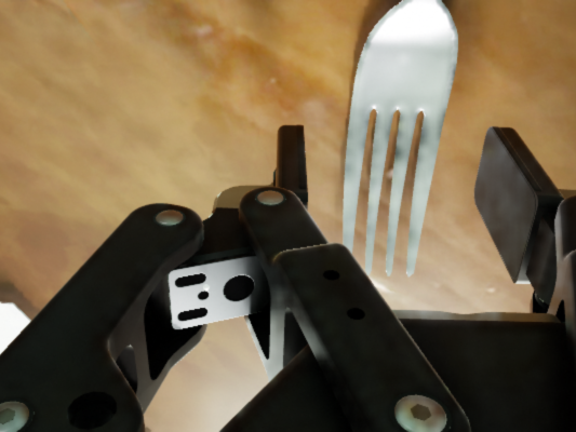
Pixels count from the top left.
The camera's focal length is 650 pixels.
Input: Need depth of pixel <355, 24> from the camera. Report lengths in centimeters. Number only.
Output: 16.8
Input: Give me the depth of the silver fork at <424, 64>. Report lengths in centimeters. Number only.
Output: 17.1
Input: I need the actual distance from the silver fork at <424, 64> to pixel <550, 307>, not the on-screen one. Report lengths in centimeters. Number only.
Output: 8.1
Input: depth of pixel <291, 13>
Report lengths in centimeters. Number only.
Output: 16.7
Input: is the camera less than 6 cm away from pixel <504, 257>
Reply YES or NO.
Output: NO.
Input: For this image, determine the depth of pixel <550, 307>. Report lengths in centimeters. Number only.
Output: 11.2
